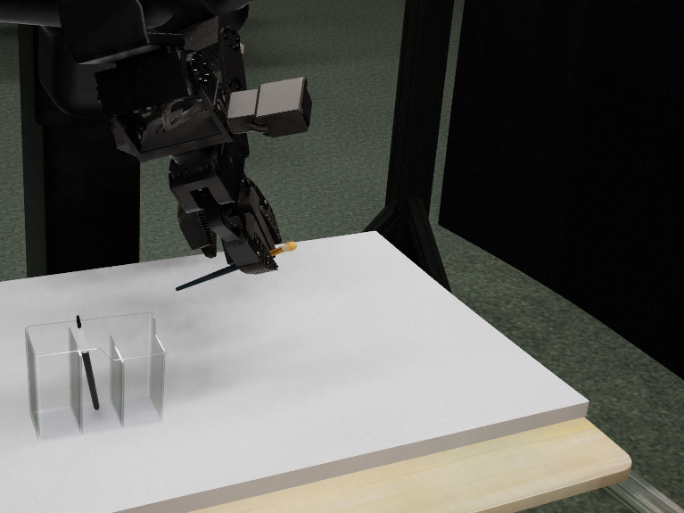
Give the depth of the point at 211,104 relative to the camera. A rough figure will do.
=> Its depth is about 106 centimetres.
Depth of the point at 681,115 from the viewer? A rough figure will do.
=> Roughly 258 centimetres from the viewpoint.
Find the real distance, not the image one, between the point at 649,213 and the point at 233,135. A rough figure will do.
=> ~182 centimetres
